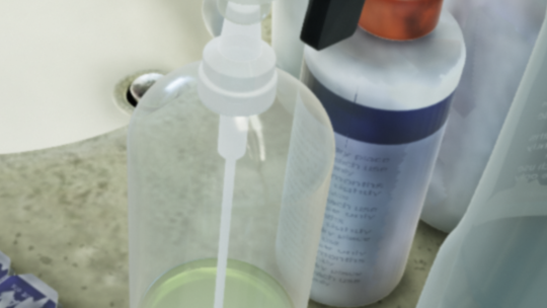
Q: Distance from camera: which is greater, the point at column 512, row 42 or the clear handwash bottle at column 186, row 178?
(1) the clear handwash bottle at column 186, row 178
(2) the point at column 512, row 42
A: 2
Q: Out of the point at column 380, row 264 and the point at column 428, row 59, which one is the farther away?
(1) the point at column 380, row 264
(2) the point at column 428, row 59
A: 1
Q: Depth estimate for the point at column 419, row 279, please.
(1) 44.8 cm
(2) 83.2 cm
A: 1
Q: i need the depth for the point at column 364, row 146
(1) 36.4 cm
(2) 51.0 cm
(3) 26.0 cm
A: 1
